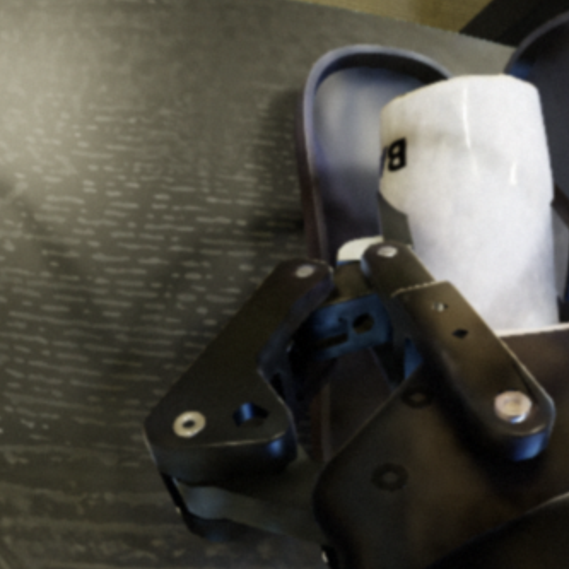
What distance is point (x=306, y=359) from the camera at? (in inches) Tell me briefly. From where the picture was taken, point (x=306, y=359) is about 5.0in away.
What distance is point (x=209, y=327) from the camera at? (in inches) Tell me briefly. From where the picture was taken, point (x=209, y=327) is about 8.1in away.
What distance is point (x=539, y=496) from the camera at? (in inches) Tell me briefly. From where the picture was taken, point (x=539, y=496) is about 2.6in away.
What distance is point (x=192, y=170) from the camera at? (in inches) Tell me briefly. From where the picture was taken, point (x=192, y=170) is about 8.1in away.
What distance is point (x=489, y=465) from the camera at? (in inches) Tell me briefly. From where the picture was taken, point (x=489, y=465) is about 2.8in away.
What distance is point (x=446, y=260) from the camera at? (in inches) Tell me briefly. From where the picture was taken, point (x=446, y=260) is about 5.4in away.
